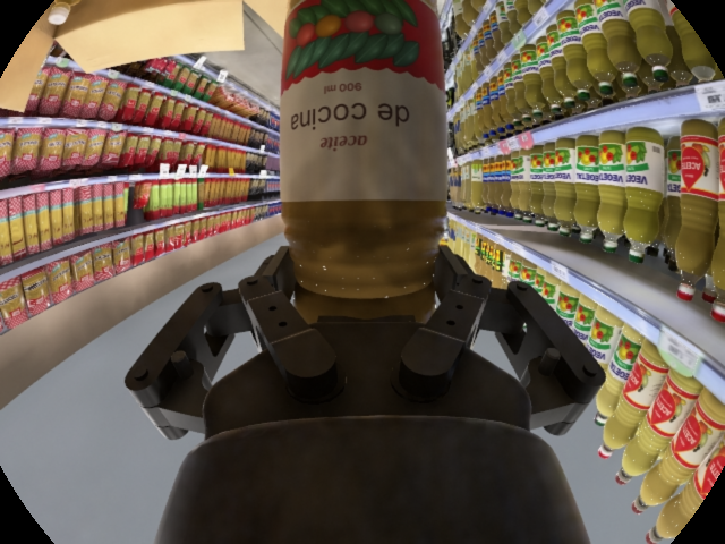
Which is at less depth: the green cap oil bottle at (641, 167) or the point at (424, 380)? Looks like the point at (424, 380).
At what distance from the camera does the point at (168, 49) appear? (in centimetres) That's 26.5 centimetres.
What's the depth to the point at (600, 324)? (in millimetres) 422 millimetres.
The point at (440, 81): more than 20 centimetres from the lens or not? no
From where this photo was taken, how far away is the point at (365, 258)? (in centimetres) Approximately 10.2 centimetres.
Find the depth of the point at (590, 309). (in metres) 0.481 metres or so.
